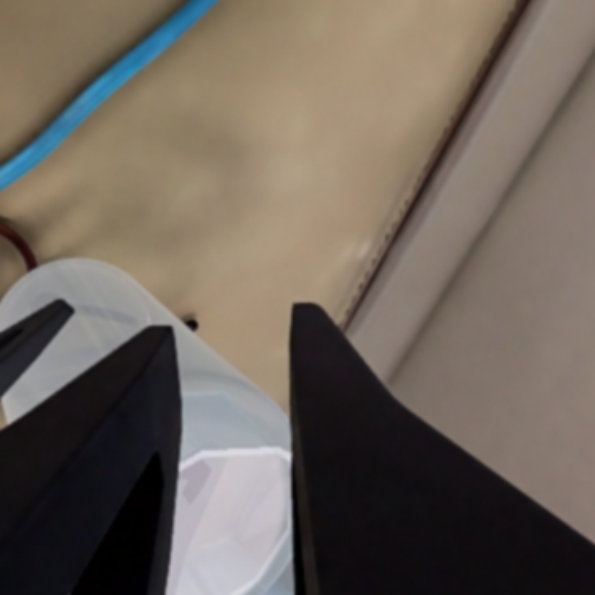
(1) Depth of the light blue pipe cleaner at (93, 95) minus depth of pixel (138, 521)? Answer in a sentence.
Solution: It's 228 mm deeper.
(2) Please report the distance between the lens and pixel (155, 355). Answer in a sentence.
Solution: It's about 88 mm away.
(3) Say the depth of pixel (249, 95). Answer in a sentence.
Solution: It's 379 mm away.
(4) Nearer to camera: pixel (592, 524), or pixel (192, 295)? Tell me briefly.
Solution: Pixel (192, 295), it seems.
